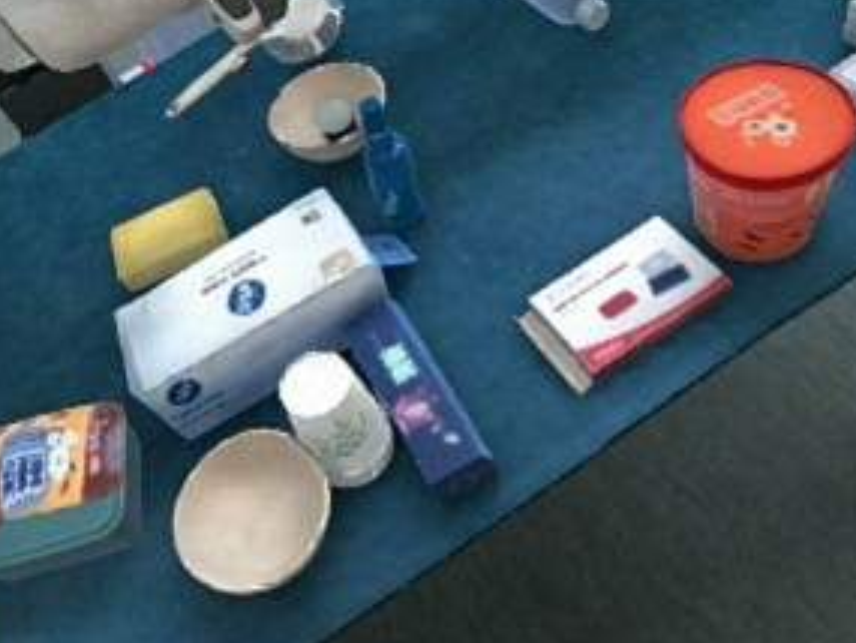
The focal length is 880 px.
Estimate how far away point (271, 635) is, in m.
0.63
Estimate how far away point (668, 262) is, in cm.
70.6
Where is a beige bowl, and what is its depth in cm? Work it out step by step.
Pixel: (220, 536)
Edges: (252, 429), (252, 591)
Span in pixels = 591 − 429 = 162 px
Real span ≈ 11.6 cm
Distance = focal length × real span / span in pixels = 880 × 11.6 / 162 = 63.0 cm
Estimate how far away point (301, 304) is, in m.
0.70
